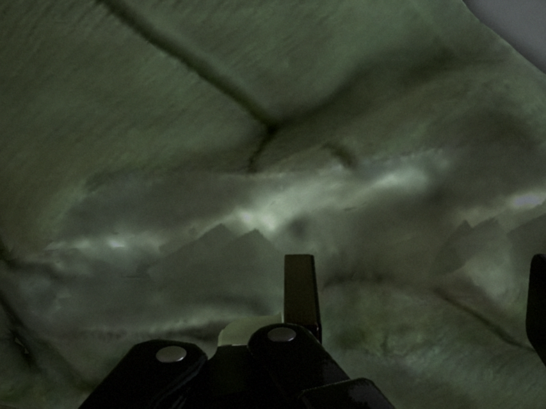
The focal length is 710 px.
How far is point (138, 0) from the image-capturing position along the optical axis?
0.684 feet

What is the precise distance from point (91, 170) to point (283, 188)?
0.06 meters

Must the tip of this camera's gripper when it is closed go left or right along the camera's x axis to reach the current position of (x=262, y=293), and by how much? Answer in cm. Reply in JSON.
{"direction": "left", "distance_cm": 3.8}

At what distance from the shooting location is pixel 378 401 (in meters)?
0.10

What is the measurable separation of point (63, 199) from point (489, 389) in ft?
0.53

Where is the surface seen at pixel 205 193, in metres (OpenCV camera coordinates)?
(-0.022, -0.003, 0.227)

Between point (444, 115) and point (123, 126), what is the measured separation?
0.334ft

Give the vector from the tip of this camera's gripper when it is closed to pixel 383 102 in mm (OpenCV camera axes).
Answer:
(1, -52, 56)

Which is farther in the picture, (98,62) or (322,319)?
(322,319)

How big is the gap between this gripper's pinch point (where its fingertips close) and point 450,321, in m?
0.09

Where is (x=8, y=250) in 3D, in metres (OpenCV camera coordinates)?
(-0.085, 0.015, 0.229)

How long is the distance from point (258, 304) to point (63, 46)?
10.0 cm

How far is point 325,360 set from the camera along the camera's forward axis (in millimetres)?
112

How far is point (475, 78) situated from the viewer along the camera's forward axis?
22.6 cm

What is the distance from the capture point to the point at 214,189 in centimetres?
22.5

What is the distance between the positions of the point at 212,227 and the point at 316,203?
0.04 meters

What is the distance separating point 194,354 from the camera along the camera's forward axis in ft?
0.38

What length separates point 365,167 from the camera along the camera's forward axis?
22.1 centimetres

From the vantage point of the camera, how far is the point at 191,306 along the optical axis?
22.9 centimetres

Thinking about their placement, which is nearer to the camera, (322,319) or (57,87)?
(57,87)

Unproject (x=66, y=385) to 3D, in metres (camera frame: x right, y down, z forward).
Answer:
(-0.071, 0.062, 0.245)

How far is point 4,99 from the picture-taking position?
224 mm

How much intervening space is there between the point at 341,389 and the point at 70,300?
0.15 metres

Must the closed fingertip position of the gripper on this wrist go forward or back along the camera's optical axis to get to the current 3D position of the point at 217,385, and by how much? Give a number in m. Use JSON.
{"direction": "back", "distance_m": 0.052}

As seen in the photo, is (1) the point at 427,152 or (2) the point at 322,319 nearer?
(1) the point at 427,152
